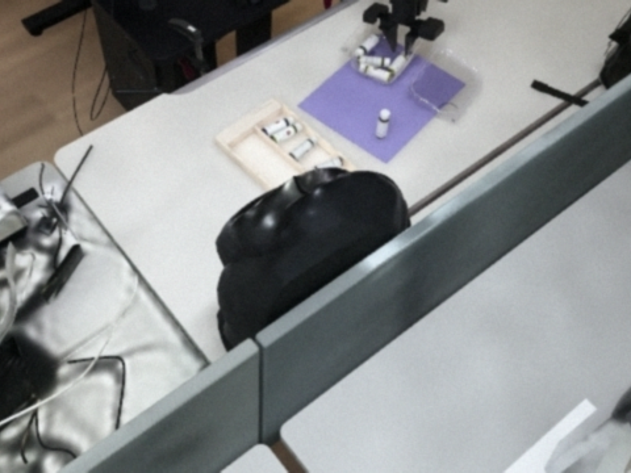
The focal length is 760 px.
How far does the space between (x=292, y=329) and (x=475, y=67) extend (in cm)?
108.7

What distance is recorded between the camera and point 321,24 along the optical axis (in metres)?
1.935

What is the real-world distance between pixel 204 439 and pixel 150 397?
279mm

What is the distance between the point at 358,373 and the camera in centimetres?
144.0

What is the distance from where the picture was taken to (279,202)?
112.1cm

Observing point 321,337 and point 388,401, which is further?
point 388,401

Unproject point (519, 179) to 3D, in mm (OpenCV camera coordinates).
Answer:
(335, -94, 1265)

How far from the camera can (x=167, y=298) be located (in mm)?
1496

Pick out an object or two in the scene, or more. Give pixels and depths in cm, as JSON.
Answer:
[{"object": "thin black slab", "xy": [67, 264], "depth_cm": 147.6}, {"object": "clear plastic container", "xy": [438, 92], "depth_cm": 180.5}]

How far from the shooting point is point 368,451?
1.363m

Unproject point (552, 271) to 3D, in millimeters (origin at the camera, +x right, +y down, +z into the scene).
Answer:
(487, 72, 1589)

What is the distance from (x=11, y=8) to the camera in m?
2.914

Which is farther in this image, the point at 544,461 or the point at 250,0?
the point at 250,0

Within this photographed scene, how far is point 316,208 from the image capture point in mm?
1075

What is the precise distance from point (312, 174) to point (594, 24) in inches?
47.09

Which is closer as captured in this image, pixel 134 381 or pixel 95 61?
pixel 134 381

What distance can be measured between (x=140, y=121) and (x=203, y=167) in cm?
20.0

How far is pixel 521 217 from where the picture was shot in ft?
4.795
